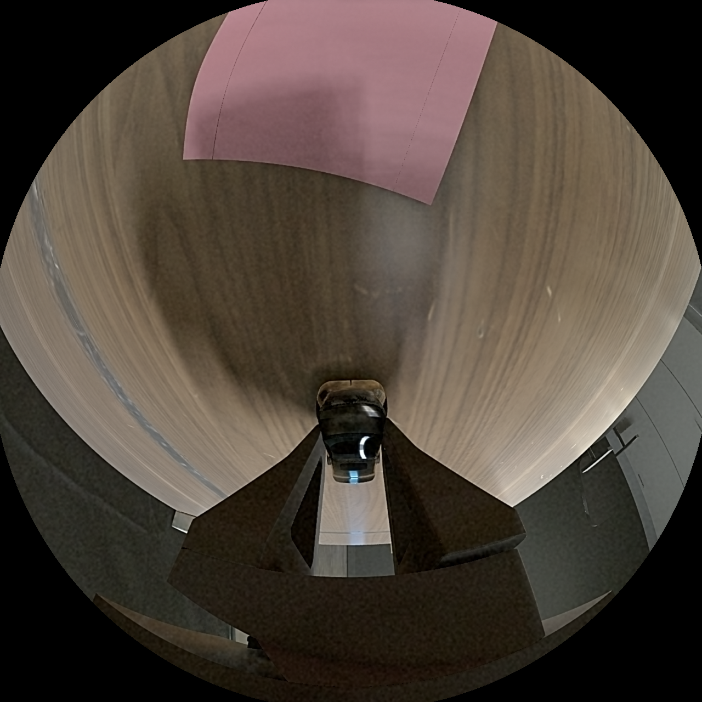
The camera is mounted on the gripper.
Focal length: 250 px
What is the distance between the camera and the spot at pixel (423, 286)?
About 0.078 m
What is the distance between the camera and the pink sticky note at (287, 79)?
About 0.035 m
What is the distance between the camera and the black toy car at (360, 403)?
About 0.092 m
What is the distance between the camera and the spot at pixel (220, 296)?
About 0.079 m
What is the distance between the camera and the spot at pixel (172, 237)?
About 0.063 m
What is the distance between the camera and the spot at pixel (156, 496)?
About 0.340 m
